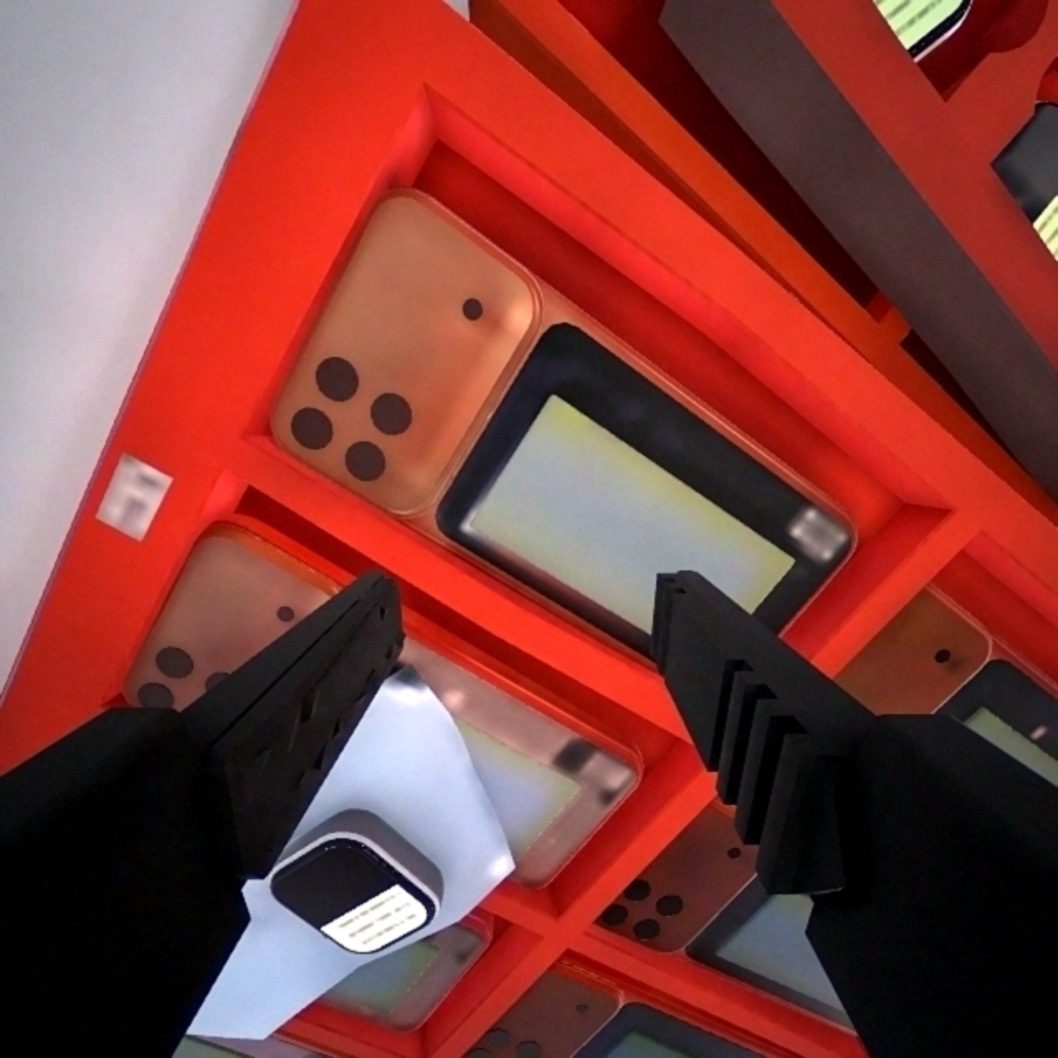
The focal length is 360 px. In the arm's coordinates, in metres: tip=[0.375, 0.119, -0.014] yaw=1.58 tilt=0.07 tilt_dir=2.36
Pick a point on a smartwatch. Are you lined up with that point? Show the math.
Smartwatch: pixel (377, 900)
Spot straight below the gripper: (525, 546)
Error right in the picture ≈ -0.049 m
Error up in the picture ≈ -0.113 m
Picture right, in the arm's axes = (cos(yaw), sin(yaw)) = (cos(1.58), sin(1.58)) = (-0.009, 1.000)
Picture up, in the arm's axes = (-sin(yaw), cos(yaw)) = (-1.000, -0.009)
Move = error right × picture right + error up × picture up = -0.049 × (-0.009, 1.000) + (-0.113) × (-1.000, -0.009) = (0.113, -0.048) m
Goal = tip + move = (0.375, 0.119) + (0.113, -0.048) = (0.488, 0.071) m
Length of the move = √(0.113² + (-0.048)²) = 0.123 m
Lined up (within 0.02 m)? 0.123 ≥ 0.02, so no
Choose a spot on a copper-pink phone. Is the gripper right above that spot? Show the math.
Copper-pink phone: pixel (569, 787)
Spot straight below the gripper: (525, 546)
Error right in the picture ≈ 0.014 m
Error up in the picture ≈ -0.090 m
Picture right, in the arm's axes = (cos(yaw), sin(yaw)) = (cos(1.58), sin(1.58)) = (-0.009, 1.000)
Picture up, in the arm's axes = (-sin(yaw), cos(yaw)) = (-1.000, -0.009)
Move = error right × picture right + error up × picture up = 0.014 × (-0.009, 1.000) + (-0.090) × (-1.000, -0.009) = (0.090, 0.015) m
Goal = tip + move = (0.375, 0.119) + (0.090, 0.015) = (0.465, 0.134) m
Length of the move = √(0.090² + 0.015²) = 0.091 m
Lined up (within 0.02 m)? 0.091 ≥ 0.02, so no
